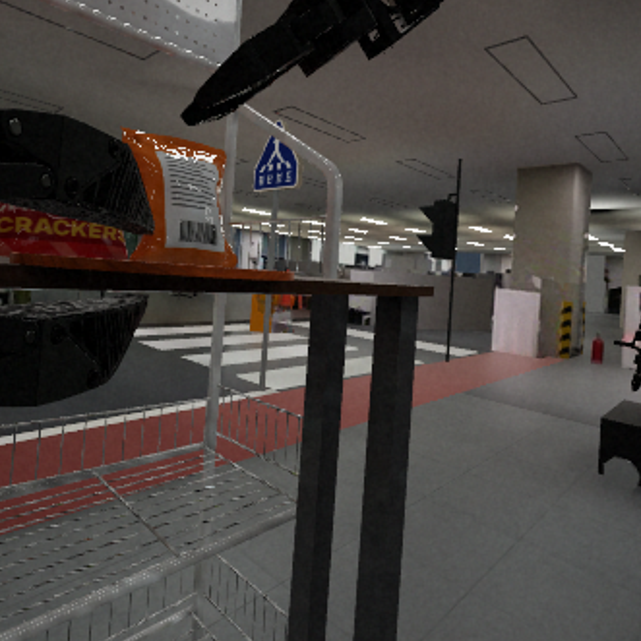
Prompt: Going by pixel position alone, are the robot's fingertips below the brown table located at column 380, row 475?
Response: No.

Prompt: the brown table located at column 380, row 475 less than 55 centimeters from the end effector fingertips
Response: Yes.

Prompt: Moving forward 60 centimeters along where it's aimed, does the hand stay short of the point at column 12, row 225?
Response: No.

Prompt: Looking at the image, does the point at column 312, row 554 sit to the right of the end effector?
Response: Yes.

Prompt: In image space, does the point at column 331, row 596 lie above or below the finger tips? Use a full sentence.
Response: The point at column 331, row 596 appears below the finger tips in the frame.

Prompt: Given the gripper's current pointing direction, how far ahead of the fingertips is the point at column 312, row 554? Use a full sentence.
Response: Moving straight along its axis, the tool tip reaches the level of the point at column 312, row 554 after 29 centimeters.

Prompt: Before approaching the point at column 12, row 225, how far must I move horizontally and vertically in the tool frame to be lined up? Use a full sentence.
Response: The alignment correction needed for the point at column 12, row 225 in the gripper's own frame is 26 centimeters to the left and 5 centimeters up.

